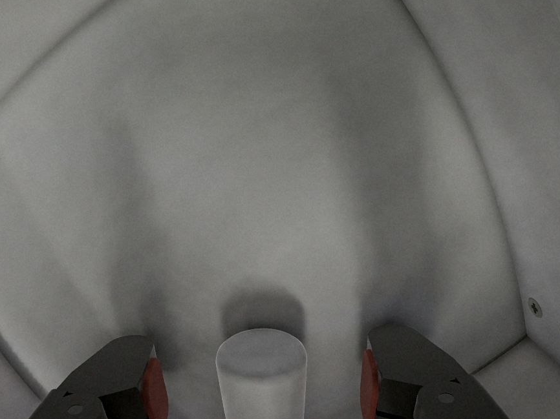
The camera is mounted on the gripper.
lens-to-spot at (321,283) distance = 15.6 cm
nearer to lens (the spot at (116,362) / the spot at (347,363)) = the spot at (116,362)
the spot at (0,364) distance from lens = 15.6 cm
spatial distance the spot at (321,283) to the spot at (184,270) = 6.5 cm
the spot at (96,292) to the spot at (0,364) straight line = 11.3 cm
the spot at (184,270) camera range = 15.3 cm
the spot at (155,208) depth = 14.6 cm
the spot at (96,292) camera depth = 15.4 cm
